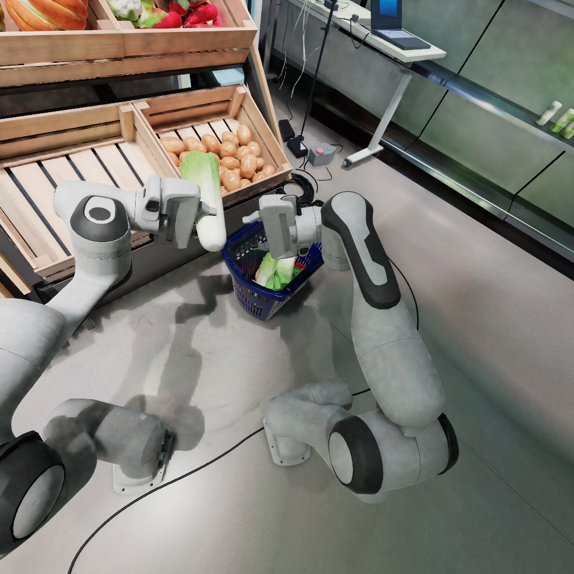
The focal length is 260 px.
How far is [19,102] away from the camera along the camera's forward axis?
92.7 cm

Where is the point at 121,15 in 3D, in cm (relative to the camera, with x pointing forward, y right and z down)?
(67.7, -42.8, -70.4)

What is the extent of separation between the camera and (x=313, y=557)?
826mm

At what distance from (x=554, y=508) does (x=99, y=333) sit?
194.7 centimetres

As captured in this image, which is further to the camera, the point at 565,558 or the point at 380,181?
the point at 380,181

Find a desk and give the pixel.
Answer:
(357, 73)

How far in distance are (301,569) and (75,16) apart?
1.573 m

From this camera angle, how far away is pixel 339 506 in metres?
0.907

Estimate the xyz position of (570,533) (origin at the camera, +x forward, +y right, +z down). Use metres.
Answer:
(1.001, 1.090, 0.948)

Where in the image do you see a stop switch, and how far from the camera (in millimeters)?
[324,151], 1927 millimeters

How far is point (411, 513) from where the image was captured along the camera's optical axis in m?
0.937

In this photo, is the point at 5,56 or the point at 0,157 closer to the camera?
the point at 5,56

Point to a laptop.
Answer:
[385,17]

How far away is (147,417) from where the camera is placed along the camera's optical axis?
0.620 meters

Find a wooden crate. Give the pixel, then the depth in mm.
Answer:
[75, 146], 814 mm

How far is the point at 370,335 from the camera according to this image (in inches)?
16.47

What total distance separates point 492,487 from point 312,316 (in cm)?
97.6

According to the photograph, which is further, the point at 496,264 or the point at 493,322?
the point at 496,264

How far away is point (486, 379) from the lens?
128.4cm

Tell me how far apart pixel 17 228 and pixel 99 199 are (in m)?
0.466

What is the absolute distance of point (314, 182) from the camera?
185.3cm
